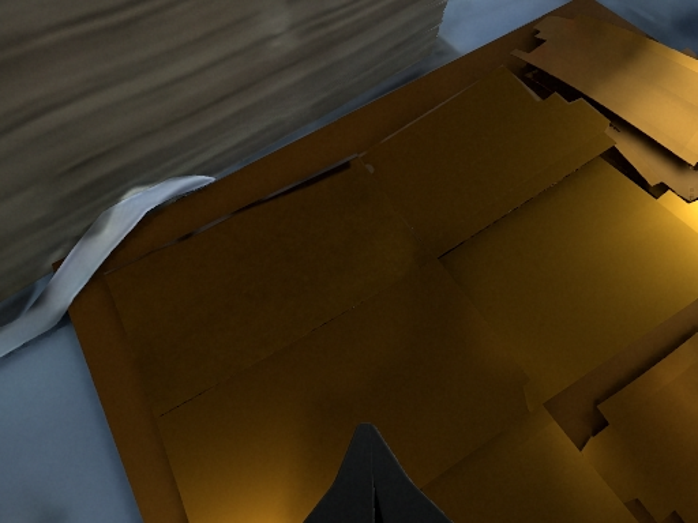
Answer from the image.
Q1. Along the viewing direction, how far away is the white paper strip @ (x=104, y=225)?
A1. Its depth is about 20.4 centimeters.

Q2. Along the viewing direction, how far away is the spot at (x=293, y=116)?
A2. Its depth is about 24.1 centimeters.

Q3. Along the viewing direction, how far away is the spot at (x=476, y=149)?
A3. Its depth is about 22.0 centimeters.

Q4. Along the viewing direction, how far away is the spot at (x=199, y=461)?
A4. Its depth is about 16.4 centimeters.

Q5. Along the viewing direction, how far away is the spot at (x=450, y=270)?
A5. Its depth is about 19.8 centimeters.

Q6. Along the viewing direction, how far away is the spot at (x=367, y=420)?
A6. Its depth is about 16.9 centimeters.

